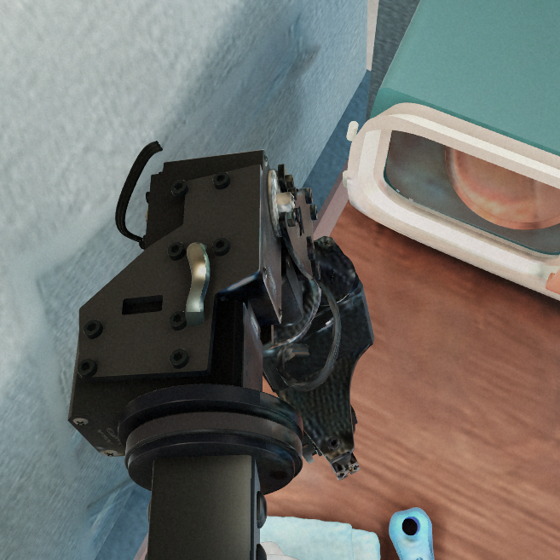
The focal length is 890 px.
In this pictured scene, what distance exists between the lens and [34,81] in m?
0.469

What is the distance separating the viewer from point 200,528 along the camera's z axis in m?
0.210

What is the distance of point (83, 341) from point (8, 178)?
0.823ft

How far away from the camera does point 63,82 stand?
47.6 cm

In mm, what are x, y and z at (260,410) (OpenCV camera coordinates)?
(-5, 32, 219)

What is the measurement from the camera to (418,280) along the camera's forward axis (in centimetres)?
53.0

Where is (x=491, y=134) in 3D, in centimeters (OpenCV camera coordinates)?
(9.6, -6.6, 40.8)

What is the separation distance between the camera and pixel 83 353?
0.235 meters

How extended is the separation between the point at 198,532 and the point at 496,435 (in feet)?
1.065

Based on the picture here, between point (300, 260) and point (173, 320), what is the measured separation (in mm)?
67

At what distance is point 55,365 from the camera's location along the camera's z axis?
1.635 ft

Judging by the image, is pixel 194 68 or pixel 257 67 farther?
pixel 257 67

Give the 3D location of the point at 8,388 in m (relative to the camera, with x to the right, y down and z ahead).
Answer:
(-0.141, 0.056, 0.466)

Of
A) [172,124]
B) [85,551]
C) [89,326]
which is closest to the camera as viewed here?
[89,326]

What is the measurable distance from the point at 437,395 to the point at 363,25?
0.375 meters

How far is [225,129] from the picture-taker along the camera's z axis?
22.69 inches

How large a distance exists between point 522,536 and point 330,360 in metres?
0.238

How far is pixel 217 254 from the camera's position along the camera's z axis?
243 mm

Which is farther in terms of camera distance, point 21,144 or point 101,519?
point 101,519

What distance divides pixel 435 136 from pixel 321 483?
204 millimetres

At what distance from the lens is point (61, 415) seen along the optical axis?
20.83 inches

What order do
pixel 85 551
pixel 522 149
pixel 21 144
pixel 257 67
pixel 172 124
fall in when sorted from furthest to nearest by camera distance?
pixel 85 551
pixel 257 67
pixel 172 124
pixel 21 144
pixel 522 149

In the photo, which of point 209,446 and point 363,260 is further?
point 363,260
